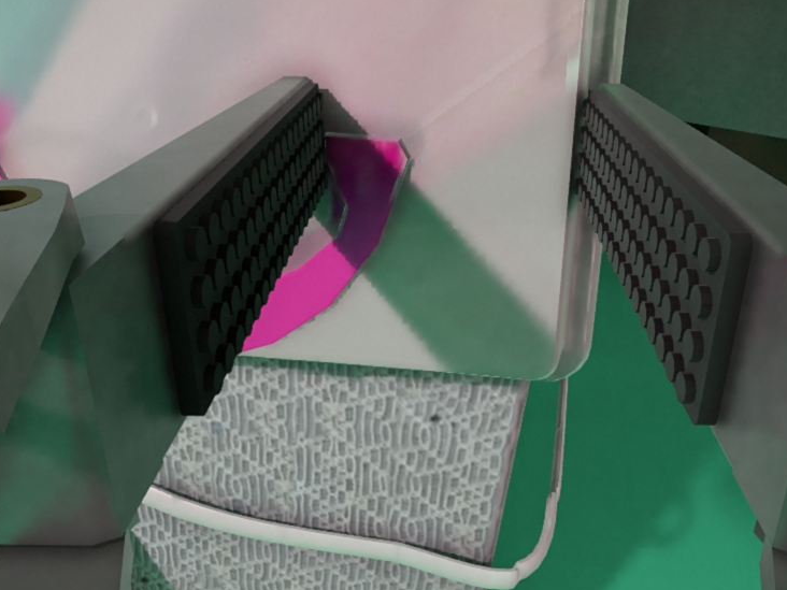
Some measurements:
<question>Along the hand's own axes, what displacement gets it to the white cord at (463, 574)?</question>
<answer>Right: 0.003 m, down: 0.132 m, forward: 0.023 m.</answer>
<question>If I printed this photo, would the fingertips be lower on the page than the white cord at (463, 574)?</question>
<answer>No.</answer>
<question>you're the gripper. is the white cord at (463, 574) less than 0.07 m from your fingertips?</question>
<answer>No.</answer>
